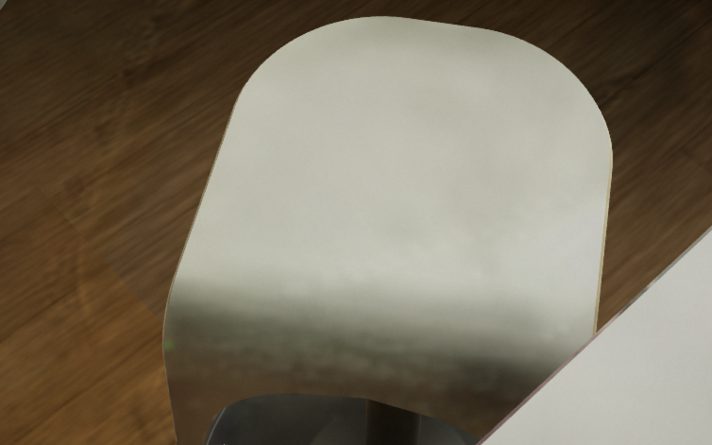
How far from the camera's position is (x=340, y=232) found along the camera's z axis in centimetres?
110.6

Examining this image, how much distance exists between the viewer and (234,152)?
1.160 metres

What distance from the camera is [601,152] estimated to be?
116.4cm

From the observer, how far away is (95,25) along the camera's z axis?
203.8 cm

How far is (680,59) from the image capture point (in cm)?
200.4

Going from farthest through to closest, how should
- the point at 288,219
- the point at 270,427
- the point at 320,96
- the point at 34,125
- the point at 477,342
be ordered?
the point at 34,125
the point at 270,427
the point at 320,96
the point at 288,219
the point at 477,342

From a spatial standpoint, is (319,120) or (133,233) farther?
(133,233)

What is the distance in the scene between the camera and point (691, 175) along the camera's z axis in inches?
73.28

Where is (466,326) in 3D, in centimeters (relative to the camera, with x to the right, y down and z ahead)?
(9.2, 8.7, 105.0)

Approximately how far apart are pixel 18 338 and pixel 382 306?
788 mm

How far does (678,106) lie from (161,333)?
86.9 centimetres

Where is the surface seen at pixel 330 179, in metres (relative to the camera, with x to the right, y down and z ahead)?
(-0.024, -0.040, 1.143)

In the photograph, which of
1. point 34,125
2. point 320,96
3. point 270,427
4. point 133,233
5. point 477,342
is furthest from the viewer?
point 34,125

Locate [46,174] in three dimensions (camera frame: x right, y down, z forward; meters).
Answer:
(-0.457, -0.071, 1.851)

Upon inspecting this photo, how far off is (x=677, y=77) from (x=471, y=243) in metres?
1.000

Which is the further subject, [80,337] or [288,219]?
[80,337]

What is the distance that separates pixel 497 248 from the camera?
1.098m

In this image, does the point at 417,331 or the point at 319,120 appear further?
the point at 319,120

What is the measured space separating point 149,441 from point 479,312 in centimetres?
67.9

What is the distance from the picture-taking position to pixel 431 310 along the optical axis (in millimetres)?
1059

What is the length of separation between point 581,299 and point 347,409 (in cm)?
59.2

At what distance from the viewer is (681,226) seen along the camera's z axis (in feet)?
5.921

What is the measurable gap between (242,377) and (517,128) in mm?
348
